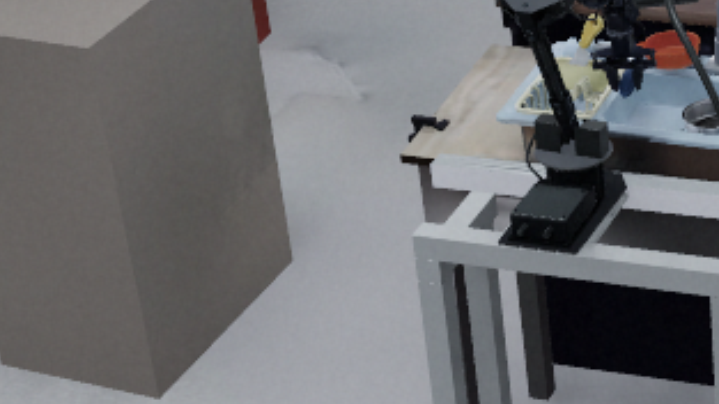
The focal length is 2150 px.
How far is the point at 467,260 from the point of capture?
3.16m

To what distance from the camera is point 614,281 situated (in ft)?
10.05

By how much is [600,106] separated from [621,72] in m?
0.10

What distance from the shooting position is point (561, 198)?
3.12 m

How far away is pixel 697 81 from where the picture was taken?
11.131 feet

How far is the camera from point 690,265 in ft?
9.87

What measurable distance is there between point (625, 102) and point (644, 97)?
55 mm

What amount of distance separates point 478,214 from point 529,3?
44.7cm

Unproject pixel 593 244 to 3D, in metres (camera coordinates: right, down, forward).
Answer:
(0.338, 0.061, 3.093)

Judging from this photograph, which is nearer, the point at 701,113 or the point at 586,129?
the point at 586,129

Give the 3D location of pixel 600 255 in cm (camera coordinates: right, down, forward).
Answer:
(34.4, 7.7, 306.1)

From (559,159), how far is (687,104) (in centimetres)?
36.0

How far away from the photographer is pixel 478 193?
132.18 inches

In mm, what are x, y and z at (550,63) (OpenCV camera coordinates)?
(270, -198, 3045)

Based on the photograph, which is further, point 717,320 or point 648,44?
point 648,44

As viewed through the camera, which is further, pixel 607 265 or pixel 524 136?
pixel 524 136

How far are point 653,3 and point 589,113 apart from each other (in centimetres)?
38.6

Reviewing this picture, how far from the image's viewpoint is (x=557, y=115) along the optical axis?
123.32 inches

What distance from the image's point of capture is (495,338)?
11.215 ft

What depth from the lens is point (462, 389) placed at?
332.1cm

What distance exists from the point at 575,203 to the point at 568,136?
114 mm
